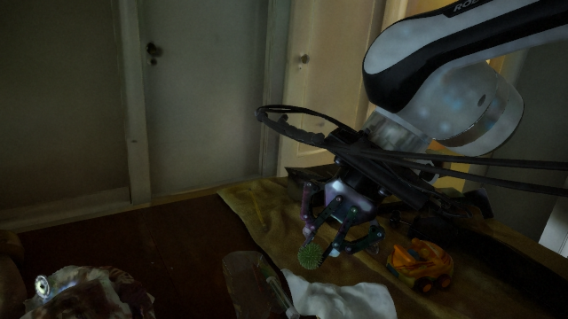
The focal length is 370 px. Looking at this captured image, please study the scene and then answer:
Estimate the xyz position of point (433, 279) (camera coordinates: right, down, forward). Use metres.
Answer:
(0.275, 0.221, 0.689)

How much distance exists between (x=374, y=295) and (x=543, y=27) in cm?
44.6

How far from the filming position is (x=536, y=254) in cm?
80.7

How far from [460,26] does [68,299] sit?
20.38 inches

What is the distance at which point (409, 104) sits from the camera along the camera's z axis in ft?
1.209

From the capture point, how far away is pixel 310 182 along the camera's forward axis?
0.537 m

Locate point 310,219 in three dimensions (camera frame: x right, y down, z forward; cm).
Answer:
(3.8, 8.7, 54.5)

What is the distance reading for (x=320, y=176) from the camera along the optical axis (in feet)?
2.942

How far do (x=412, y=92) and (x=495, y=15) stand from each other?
0.093 m

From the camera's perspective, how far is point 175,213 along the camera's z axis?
2.803 feet

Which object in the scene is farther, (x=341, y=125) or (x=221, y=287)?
(x=221, y=287)

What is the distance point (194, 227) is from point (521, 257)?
650 millimetres

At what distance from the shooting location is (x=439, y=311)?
615 mm

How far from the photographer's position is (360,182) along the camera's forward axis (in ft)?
1.614

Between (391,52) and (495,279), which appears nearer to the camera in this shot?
(391,52)

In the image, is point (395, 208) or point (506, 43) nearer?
point (506, 43)

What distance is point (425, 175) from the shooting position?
1.702 ft
